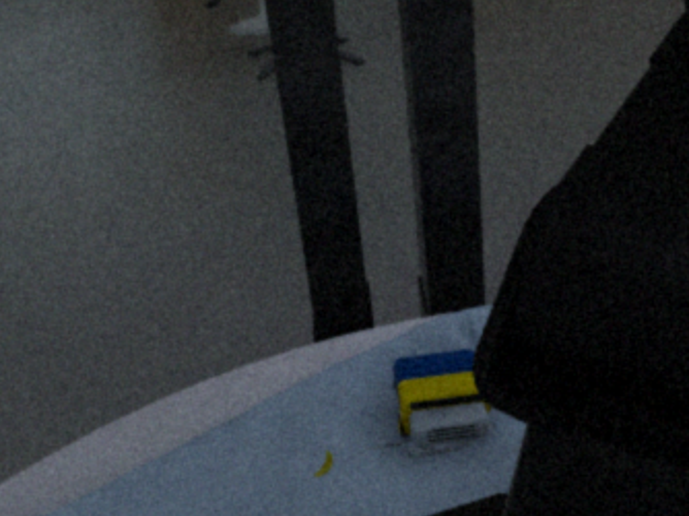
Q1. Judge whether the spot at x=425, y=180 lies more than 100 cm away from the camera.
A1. Nope.

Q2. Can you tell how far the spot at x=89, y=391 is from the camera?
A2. 181.6 cm or so.

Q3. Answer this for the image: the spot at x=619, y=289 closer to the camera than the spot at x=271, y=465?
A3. Yep.

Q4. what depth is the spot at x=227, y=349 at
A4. Close to 189.5 cm.

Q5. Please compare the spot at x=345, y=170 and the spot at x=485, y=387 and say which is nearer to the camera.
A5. The spot at x=485, y=387 is the nearer one.

